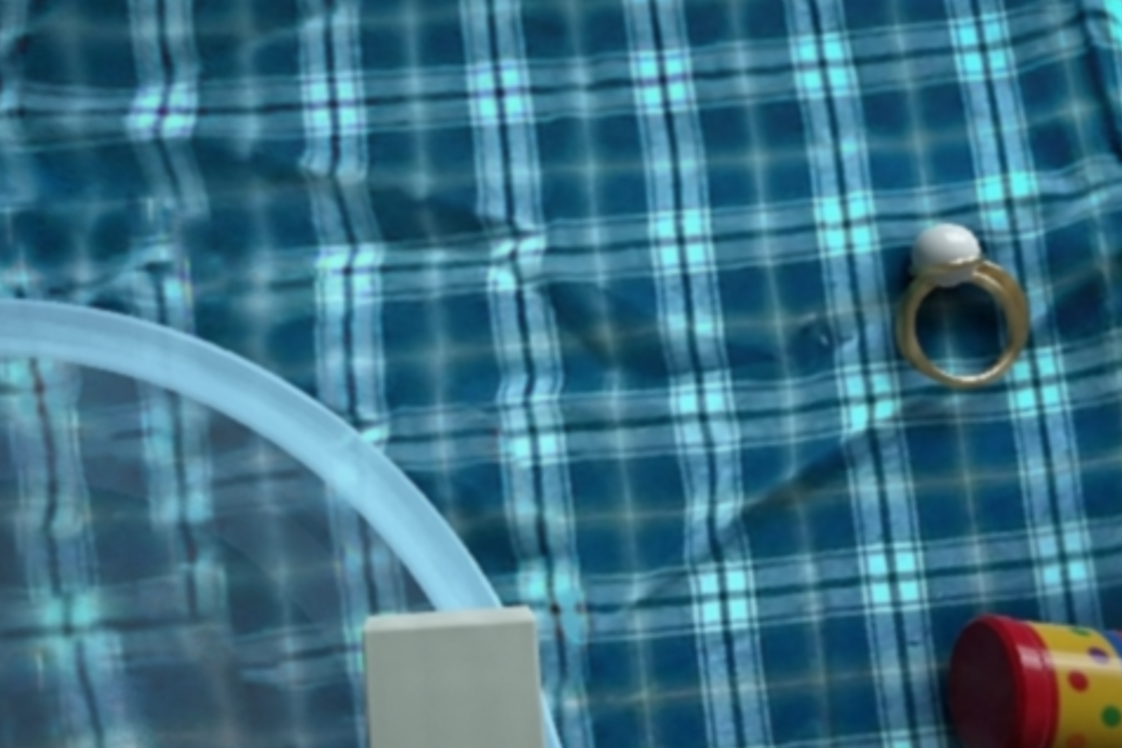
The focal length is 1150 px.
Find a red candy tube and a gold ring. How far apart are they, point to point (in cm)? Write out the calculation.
Red candy tube: pixel (1071, 685), depth ≈ 22.2 cm
Gold ring: pixel (935, 250), depth ≈ 25.1 cm
Difference in the image plane ≈ 8.6 cm
Depth difference = 25.1 − 22.2 = 2.9 cm
Total distance = √(difference in the image plane² + depth difference²) = √(8.6² + 2.9²) = 9.1 cm
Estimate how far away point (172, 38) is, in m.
0.265
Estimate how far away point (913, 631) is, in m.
0.252
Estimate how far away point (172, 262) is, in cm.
25.8
